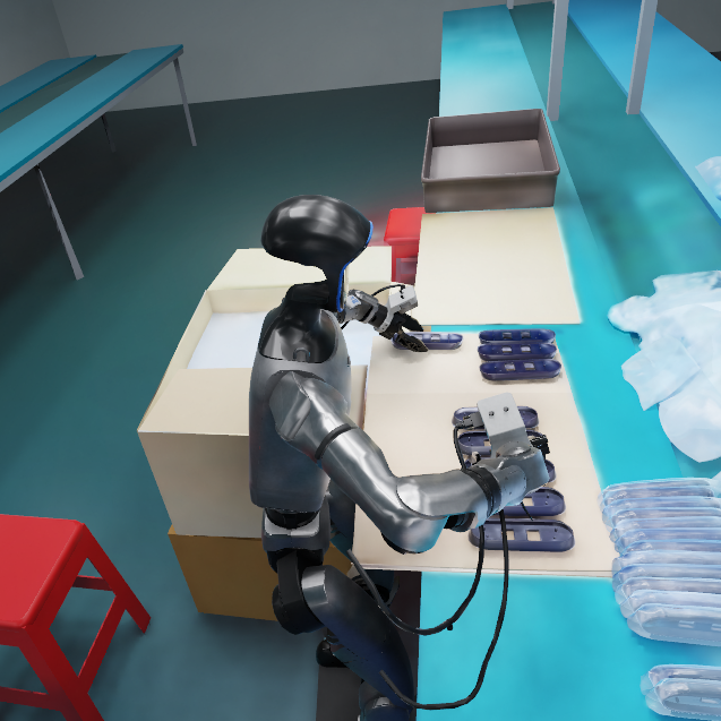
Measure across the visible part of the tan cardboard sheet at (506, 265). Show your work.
Real span ≈ 36.5 cm
Edge pixels: (416, 267), (565, 265)
Apparent span = √((565 − 416)² + (267 − 265)²) = 149 px
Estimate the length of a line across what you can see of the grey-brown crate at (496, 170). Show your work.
Real span ≈ 40.1 cm
Edge pixels: (423, 163), (556, 157)
Apparent span = √((556 − 423)² + (163 − 157)²) = 133 px
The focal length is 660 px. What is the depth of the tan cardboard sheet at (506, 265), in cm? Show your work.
Depth = focal length × real span / apparent span = 660 × 36.5 / 149 = 161.7 cm
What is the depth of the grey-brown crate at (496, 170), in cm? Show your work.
Depth = focal length × real span / apparent span = 660 × 40.1 / 133 = 199.0 cm
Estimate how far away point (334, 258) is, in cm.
80.6
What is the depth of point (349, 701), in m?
1.57
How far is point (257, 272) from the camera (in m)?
1.94
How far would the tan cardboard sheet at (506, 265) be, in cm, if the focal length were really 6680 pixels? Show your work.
Depth = focal length × real span / apparent span = 6680 × 36.5 / 149 = 1636.4 cm
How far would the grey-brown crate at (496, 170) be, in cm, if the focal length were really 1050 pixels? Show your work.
Depth = focal length × real span / apparent span = 1050 × 40.1 / 133 = 316.6 cm
